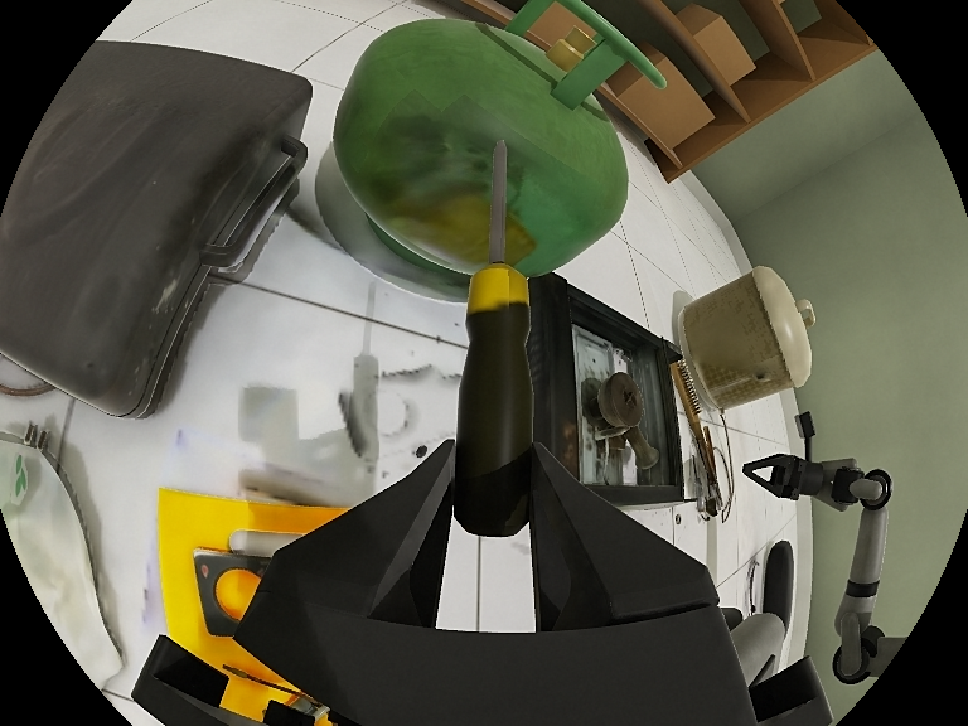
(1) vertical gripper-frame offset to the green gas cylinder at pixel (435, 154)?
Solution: Up 115 mm.
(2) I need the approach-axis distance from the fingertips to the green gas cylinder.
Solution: 142 mm.
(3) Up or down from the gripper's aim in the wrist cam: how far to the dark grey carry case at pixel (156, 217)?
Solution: Up 102 mm.
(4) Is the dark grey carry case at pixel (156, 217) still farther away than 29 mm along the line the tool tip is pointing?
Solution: Yes.
